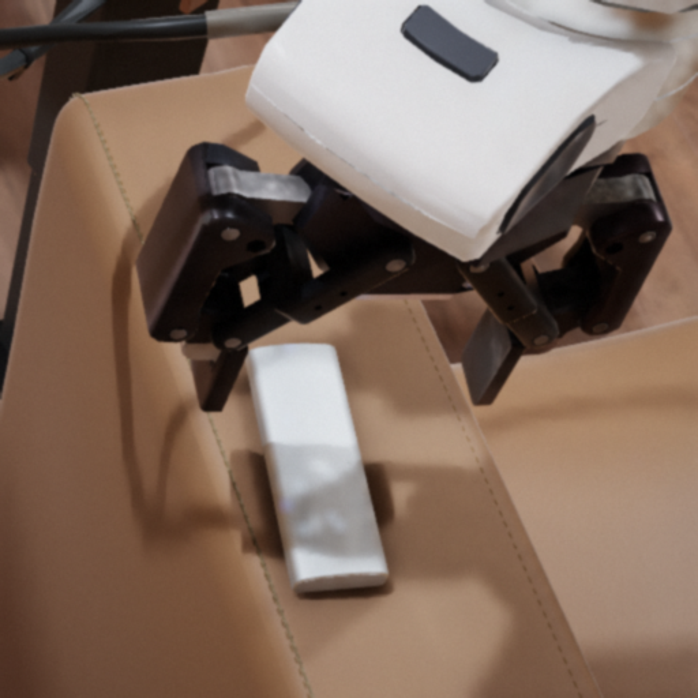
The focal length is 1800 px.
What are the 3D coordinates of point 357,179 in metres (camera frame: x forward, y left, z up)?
(0.385, -0.002, 0.036)

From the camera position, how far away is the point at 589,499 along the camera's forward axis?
906mm

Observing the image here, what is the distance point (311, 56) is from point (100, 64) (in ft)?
2.299

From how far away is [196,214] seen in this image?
475mm

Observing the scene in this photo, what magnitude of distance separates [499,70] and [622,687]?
52.3 cm

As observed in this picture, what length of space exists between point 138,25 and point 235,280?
11.6 cm

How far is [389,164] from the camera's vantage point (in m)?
0.379

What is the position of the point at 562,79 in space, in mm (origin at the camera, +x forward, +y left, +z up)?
(388, -46, 58)

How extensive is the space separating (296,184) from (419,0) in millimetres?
105

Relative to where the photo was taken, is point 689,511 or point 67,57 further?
point 67,57

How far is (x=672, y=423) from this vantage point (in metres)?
0.950

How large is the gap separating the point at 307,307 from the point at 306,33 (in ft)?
0.435

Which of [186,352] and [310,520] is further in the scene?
[310,520]

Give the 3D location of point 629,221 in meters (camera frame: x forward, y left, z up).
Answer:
(0.514, -0.080, 0.036)

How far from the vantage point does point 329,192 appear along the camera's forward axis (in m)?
0.478

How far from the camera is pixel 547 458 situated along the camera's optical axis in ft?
3.016

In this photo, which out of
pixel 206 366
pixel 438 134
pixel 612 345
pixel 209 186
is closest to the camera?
pixel 438 134

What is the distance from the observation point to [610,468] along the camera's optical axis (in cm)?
92.1

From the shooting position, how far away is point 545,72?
15.29 inches

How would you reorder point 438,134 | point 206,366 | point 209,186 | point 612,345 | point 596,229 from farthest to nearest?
point 612,345 > point 206,366 > point 596,229 > point 209,186 > point 438,134

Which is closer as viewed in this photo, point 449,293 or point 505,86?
point 505,86

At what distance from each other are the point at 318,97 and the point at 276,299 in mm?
135

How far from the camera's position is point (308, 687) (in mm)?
560
